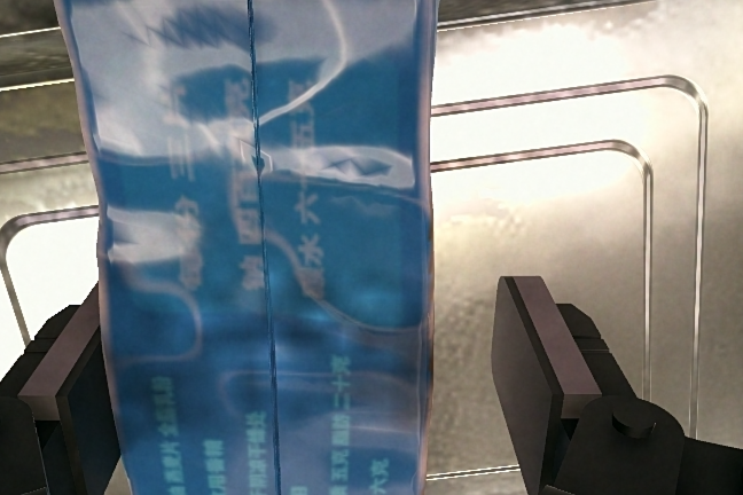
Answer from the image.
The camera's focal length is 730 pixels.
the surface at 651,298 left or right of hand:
right
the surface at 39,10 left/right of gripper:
left
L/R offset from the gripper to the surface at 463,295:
right by 0.03 meters
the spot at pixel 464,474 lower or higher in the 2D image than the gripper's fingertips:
lower
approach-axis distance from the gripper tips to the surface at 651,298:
0.04 meters
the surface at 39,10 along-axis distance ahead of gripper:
0.02 meters
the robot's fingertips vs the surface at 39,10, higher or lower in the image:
lower
